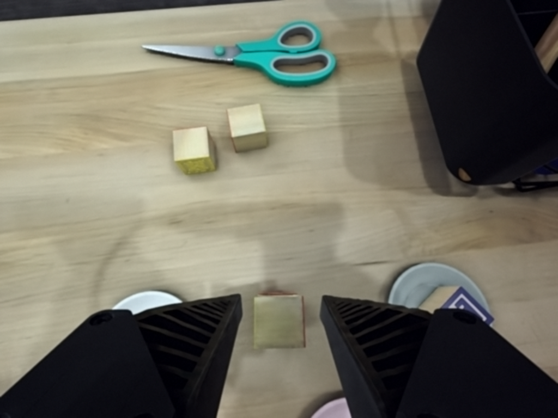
Along the camera's viewing axis, the wooden block at x=247, y=133 is 23.1 cm out.
Between the black wire rack at x=541, y=185 and the teal scissors at x=273, y=47, the one that comes first in depth is the black wire rack.
Relative to the camera, the spot at pixel x=134, y=59 sits at a depth of 28.9 cm.
From where the picture was taken, the spot at pixel x=479, y=24 is about 16.5 cm away.
